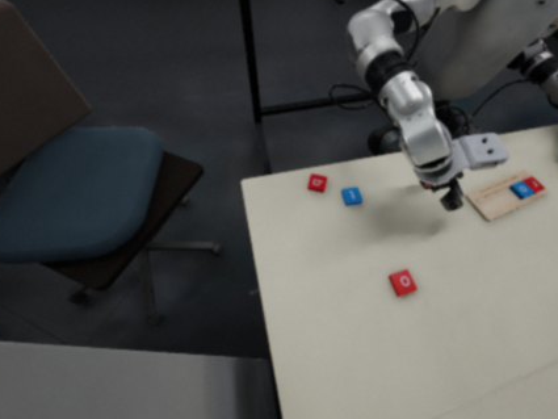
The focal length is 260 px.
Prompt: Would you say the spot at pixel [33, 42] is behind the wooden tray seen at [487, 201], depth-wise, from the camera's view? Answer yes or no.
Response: Yes

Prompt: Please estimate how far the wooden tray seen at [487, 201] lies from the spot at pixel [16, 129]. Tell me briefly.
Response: roughly 46.3 in

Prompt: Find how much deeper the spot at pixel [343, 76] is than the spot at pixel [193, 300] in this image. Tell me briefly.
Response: The spot at pixel [343, 76] is 28.0 in farther back.

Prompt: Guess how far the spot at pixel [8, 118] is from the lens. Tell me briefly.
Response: Maybe 30.4 in.

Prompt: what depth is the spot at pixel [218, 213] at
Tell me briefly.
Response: Somewhere near 53.1 in.

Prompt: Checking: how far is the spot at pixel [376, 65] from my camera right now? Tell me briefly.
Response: I'd say 12.4 in.

